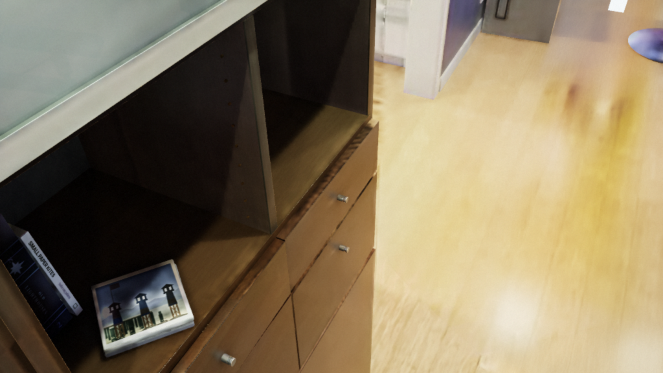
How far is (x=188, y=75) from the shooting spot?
68.3 centimetres

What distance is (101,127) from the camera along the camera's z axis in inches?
33.16

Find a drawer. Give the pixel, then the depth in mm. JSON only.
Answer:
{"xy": [316, 294], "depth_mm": 998}

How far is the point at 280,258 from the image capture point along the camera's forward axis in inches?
31.99

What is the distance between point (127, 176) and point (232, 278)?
0.927 ft

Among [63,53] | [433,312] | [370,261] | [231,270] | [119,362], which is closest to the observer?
[63,53]

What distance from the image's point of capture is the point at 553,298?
2.05 m

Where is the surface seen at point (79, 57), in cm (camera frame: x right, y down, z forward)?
(-18.2, -9.3, 39.9)

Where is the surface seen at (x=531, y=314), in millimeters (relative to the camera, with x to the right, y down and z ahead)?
(722, 462, 1997)

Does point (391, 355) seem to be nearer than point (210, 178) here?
No

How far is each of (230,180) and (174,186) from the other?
12.6 cm

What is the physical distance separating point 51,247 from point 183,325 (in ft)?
0.86

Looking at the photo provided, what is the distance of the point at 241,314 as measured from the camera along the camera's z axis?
746 mm

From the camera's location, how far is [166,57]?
473 mm

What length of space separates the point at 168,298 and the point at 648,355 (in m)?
1.78

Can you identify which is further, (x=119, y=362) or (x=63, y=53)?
(x=119, y=362)

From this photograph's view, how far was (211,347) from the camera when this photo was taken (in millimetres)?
693

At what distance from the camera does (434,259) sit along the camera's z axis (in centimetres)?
220.2
